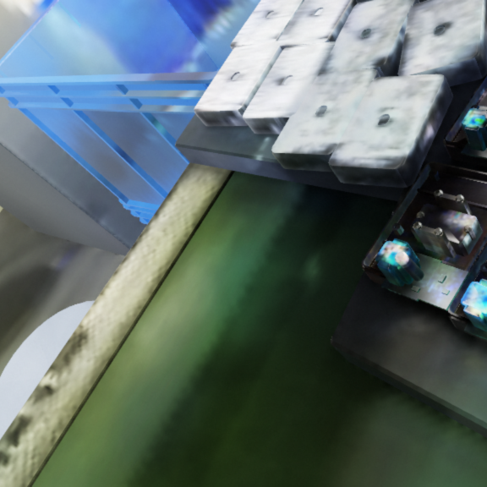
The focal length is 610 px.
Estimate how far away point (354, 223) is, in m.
0.500
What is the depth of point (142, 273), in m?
0.582
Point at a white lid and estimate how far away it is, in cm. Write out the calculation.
Position in the image: (383, 139)
Edges: (365, 184), (415, 75)
Size in pixels = √((415 - 365)² + (184 - 75)²) = 120 px
Actual size ≈ 9.9 cm
Distance from the camera = focal length × actual size / size in pixels = 610 × 9.9 / 120 = 50.3 cm
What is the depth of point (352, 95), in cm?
51.0
